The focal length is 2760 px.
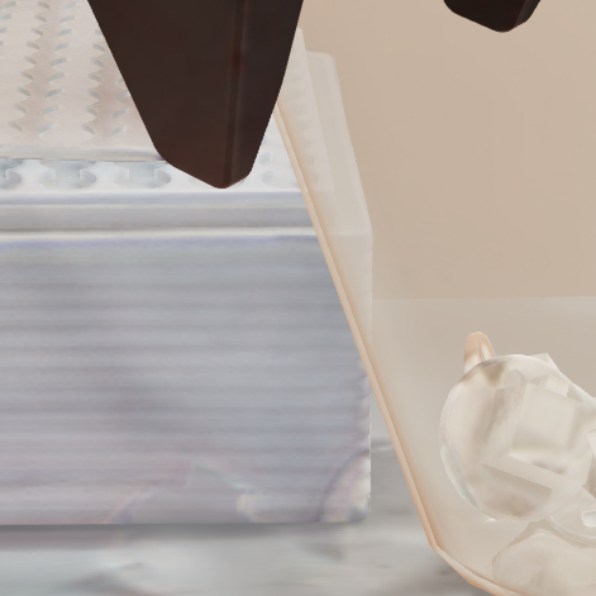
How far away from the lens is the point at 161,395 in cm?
57.9

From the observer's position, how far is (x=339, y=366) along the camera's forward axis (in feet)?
1.90

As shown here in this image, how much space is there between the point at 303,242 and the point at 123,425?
0.06 metres

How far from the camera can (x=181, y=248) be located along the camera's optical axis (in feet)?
1.87

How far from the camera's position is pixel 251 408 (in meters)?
0.58

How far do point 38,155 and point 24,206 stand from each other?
0.02m

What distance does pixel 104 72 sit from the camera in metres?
0.63

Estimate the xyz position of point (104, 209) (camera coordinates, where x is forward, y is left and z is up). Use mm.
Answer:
(570, 40, 18)

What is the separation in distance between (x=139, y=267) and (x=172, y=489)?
5.0cm

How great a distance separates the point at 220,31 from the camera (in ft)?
0.91

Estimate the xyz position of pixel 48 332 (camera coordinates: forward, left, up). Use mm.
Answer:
(573, 51, -7)

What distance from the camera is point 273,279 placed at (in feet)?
1.88

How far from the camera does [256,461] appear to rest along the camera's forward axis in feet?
1.92

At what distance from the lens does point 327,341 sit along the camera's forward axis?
0.58 meters

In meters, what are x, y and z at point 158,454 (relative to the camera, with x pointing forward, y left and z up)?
(0.583, 0.029, -0.033)

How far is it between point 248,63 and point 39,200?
0.29 metres
